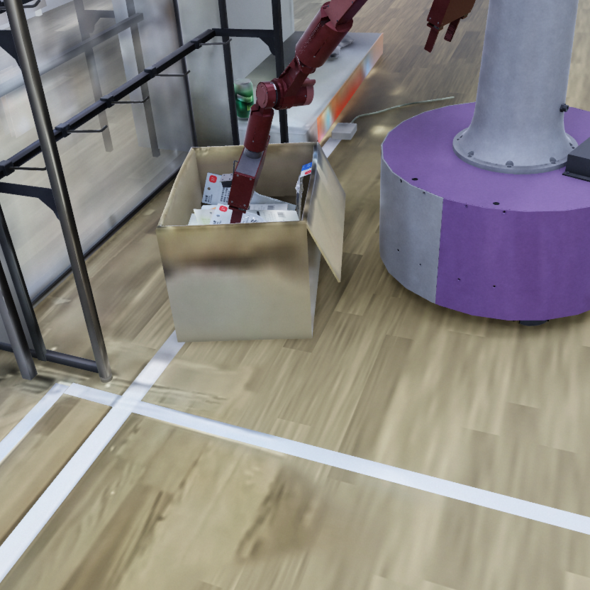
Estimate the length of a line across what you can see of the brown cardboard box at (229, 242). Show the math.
True size ≈ 40.2 cm
Opposite edges: (158, 244), (343, 239)
Size in pixels = √((343 − 158)² + (244 − 239)²) = 185 px
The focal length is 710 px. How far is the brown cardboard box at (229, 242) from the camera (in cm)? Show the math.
Depth = focal length × true size / size in pixels = 710 × 40.2 / 185 = 154.3 cm
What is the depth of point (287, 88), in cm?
133.7
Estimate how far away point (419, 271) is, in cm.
150.8
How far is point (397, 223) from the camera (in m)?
1.519
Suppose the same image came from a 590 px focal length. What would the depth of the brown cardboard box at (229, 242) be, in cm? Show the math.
Depth = focal length × true size / size in pixels = 590 × 40.2 / 185 = 128.2 cm
